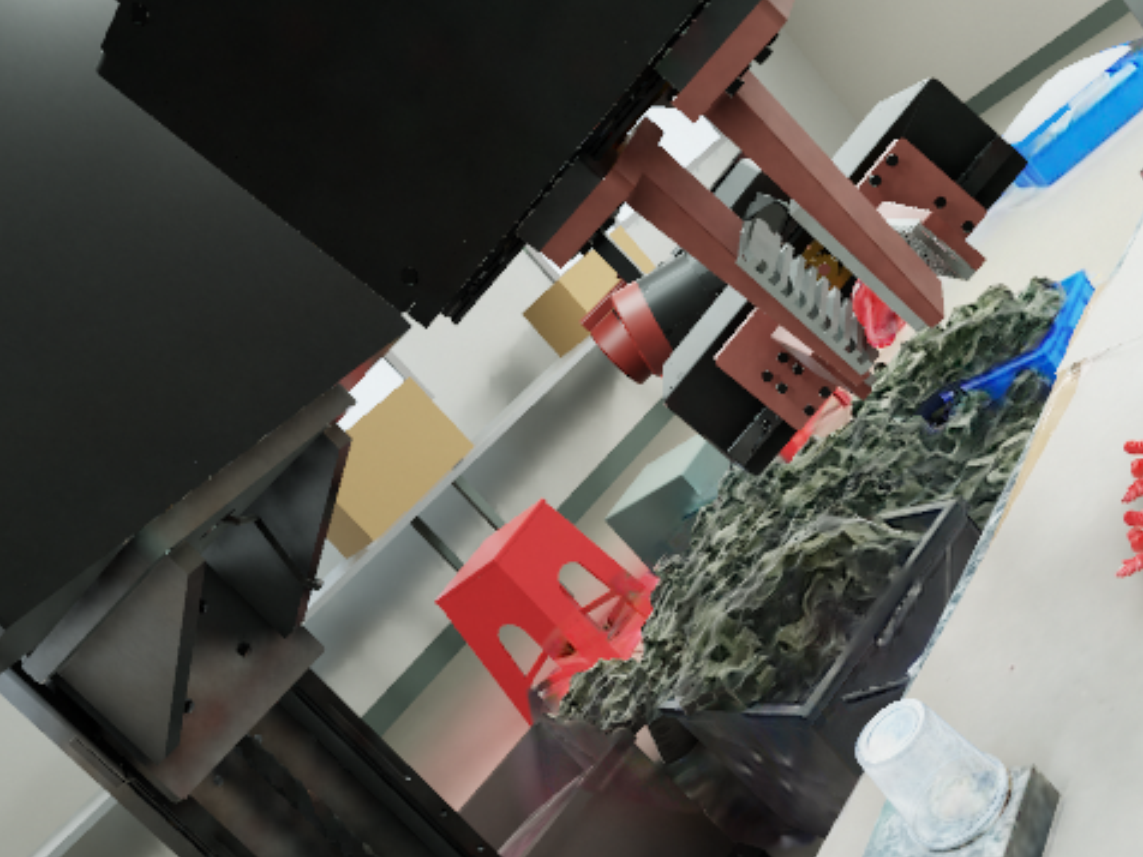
How wide is the clear cup where the fingers would close on it?
About 3.1 cm
